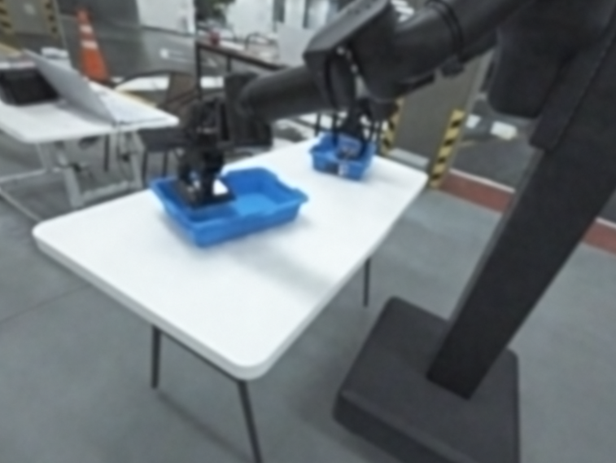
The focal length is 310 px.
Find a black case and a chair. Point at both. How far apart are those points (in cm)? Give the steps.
Black case: pixel (39, 90), depth: about 133.9 cm
Chair: pixel (182, 90), depth: about 234.4 cm
Offset across the image: about 45.5 cm
Depth offset = 234.4 - 133.9 = 100.5 cm
Total distance = sqrt(offset across the image^2 + depth offset^2) = sqrt(45.5^2 + 100.5^2) = 110.3 cm
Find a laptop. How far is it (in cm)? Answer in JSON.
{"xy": [73, 79], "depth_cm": 120.8}
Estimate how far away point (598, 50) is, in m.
0.561
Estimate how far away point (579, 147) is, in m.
0.647
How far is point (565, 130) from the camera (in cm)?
64.6
